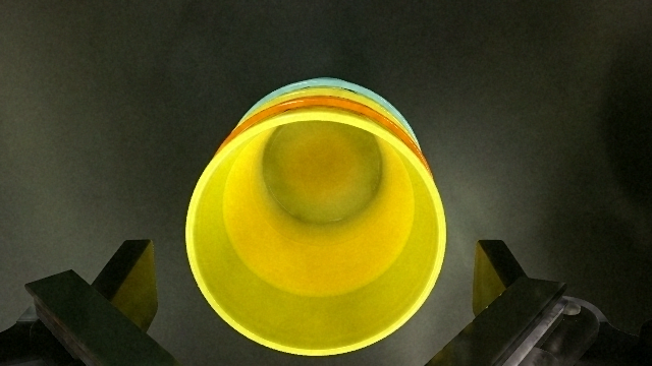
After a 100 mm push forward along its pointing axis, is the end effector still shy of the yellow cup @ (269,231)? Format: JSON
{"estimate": false}
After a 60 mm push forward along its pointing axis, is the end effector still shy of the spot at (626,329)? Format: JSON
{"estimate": true}
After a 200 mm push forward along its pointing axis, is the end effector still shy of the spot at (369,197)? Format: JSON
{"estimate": false}
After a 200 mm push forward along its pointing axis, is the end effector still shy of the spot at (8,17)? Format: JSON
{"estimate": false}
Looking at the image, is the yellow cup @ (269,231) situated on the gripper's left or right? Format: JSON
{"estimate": "left"}
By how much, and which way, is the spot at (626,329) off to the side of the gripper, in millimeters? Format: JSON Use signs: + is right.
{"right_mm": 172}
